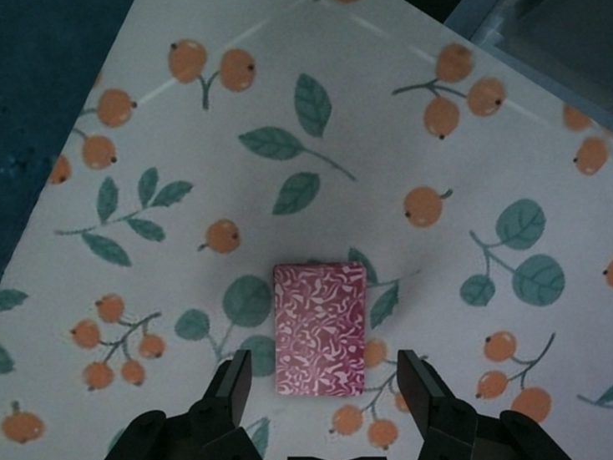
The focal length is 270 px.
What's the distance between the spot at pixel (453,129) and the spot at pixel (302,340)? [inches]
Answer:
6.3in.
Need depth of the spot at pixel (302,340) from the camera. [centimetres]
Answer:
17.3cm.
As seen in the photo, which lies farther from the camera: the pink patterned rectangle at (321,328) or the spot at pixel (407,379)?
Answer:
The pink patterned rectangle at (321,328).
